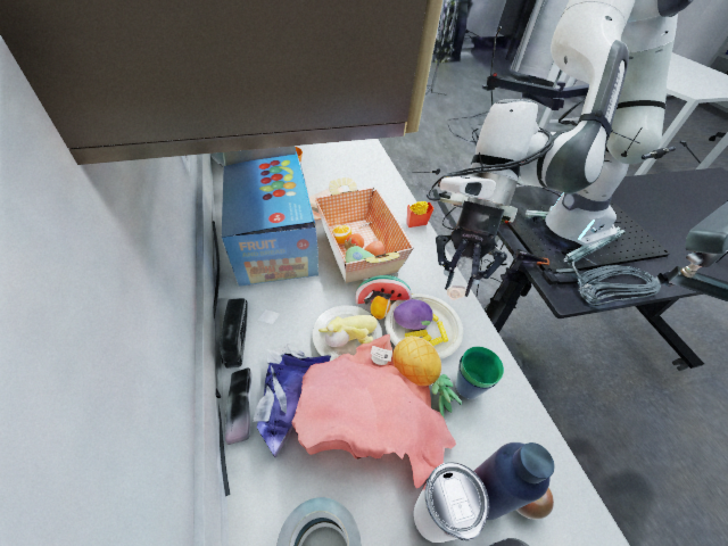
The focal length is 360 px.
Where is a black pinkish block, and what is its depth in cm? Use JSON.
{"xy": [237, 435], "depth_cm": 63.5}
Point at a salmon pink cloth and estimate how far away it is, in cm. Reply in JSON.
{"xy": [390, 420], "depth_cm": 60.7}
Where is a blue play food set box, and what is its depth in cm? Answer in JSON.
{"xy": [256, 232], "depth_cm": 78.4}
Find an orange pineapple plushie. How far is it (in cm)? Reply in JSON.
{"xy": [420, 355], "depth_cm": 68.7}
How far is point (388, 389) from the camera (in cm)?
64.2
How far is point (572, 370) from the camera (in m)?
1.773
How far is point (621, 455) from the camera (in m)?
1.516
